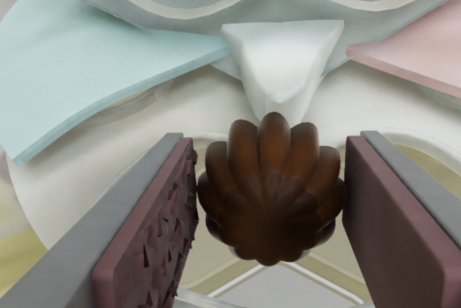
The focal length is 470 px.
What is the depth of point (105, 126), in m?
0.106
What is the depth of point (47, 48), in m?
0.101
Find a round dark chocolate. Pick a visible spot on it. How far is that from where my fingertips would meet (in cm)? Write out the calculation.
Where the fingertips would meet: pixel (271, 180), depth: about 9.8 cm
Round dark chocolate: pixel (261, 209), depth: about 7.8 cm
Forward = object depth - fingertip depth = 7.8 - 9.8 = -2.0 cm
Right of the fingertips: about -0.2 cm
Down from the fingertips: about 0.5 cm
Total distance = sqrt(forward^2 + right^2 + down^2) = sqrt((-2.0)^2 + (-0.2)^2 + 0.5^2) = 2.1 cm
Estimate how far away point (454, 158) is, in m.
0.097
